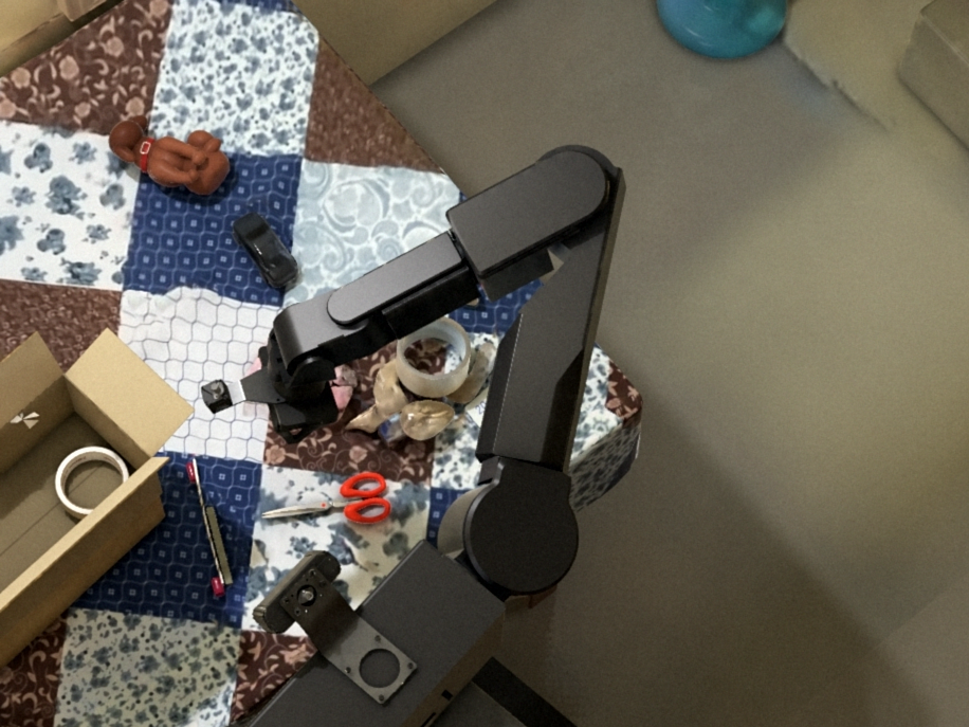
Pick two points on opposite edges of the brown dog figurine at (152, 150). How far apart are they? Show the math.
Real size ≈ 15.0 cm
Edge pixels: (108, 139), (229, 169)
Apparent size = √((229 − 108)² + (169 − 139)²) = 125 px
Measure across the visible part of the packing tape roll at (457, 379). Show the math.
Real size ≈ 9.4 cm
Edge pixels: (420, 395), (462, 327)
Apparent size = √((462 − 420)² + (395 − 327)²) = 80 px
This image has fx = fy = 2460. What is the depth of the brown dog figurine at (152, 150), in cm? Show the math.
Depth = focal length × real size / apparent size = 2460 × 15.0 / 125 = 295.2 cm
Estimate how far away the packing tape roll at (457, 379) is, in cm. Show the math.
Depth = focal length × real size / apparent size = 2460 × 9.4 / 80 = 289.1 cm
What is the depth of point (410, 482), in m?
2.887
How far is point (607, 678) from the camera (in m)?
3.542
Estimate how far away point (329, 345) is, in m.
2.543
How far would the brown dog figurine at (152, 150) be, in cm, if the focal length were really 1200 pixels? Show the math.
Depth = focal length × real size / apparent size = 1200 × 15.0 / 125 = 144.0 cm
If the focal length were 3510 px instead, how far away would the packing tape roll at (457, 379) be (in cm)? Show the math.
Depth = focal length × real size / apparent size = 3510 × 9.4 / 80 = 412.4 cm
